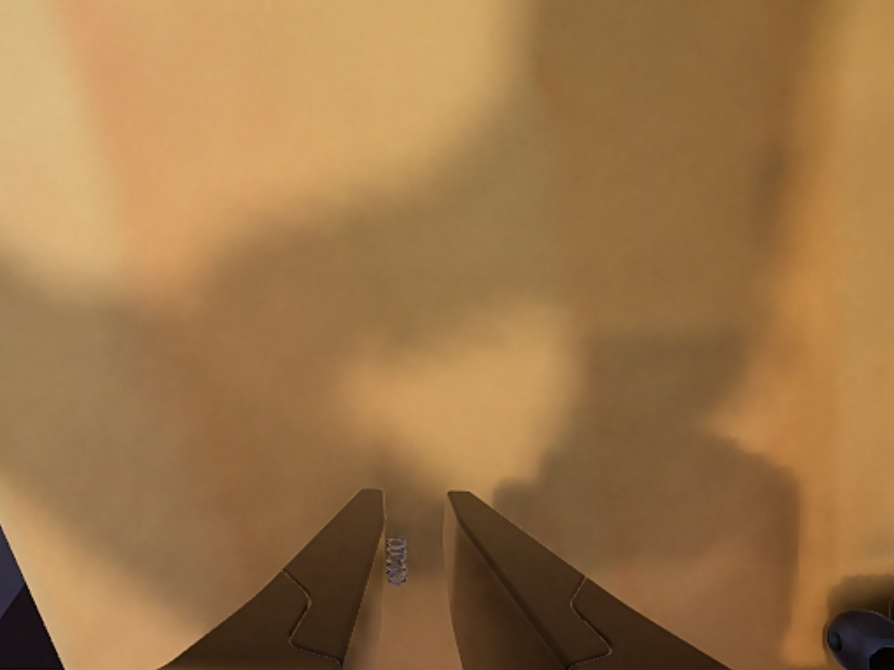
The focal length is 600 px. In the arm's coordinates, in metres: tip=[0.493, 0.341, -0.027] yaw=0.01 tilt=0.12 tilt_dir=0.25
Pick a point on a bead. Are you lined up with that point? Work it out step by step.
Bead: pixel (868, 648)
Going straight down, the gripper lands at: (386, 443)
Gap right in the image ~ 0.125 m
Gap up in the image ~ -0.055 m
Image right, in the arm's axes = (cos(yaw), sin(yaw)) = (cos(0.01), sin(0.01)) = (1.000, 0.010)
Image up, in the arm's axes = (-sin(yaw), cos(yaw)) = (-0.010, 1.000)
Move = gap right * image right + gap up * image up = 0.125 * (1.000, 0.010) + (-0.055) * (-0.010, 1.000) = (0.126, -0.054) m
Goal = tip + move = (0.493, 0.341) + (0.126, -0.054) = (0.619, 0.287) m
Length of the move = sqrt(0.126**2 + (-0.054)**2) = 0.137 m
Lined up (within 0.02 m)? 0.137 >= 0.02, so no
